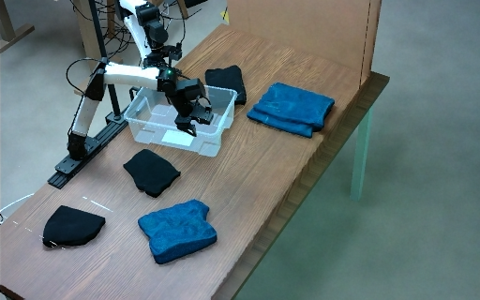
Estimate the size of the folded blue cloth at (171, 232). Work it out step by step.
True span ≈ 21.2 cm
Opposite edges: (149, 241), (206, 219)
Span in the image = √((206 − 149)² + (241 − 219)²) = 61 px
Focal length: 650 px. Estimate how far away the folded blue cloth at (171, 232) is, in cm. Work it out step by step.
Depth = focal length × true span / span in the image = 650 × 21.2 / 61 = 225.9 cm
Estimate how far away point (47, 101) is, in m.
3.992
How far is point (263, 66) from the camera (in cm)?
291.6
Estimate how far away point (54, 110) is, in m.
3.932
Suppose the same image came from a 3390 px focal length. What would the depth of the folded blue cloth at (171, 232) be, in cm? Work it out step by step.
Depth = focal length × true span / span in the image = 3390 × 21.2 / 61 = 1178.2 cm
